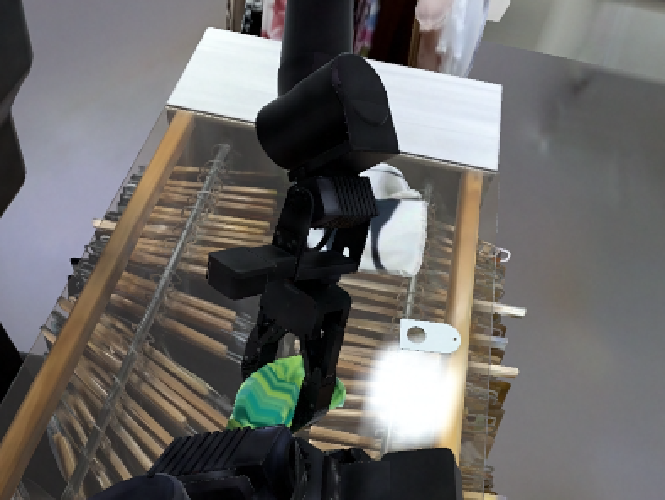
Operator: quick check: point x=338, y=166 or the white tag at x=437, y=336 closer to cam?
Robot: Point x=338, y=166
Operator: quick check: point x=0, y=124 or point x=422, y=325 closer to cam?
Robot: Point x=0, y=124
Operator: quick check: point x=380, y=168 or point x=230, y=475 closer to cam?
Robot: Point x=230, y=475
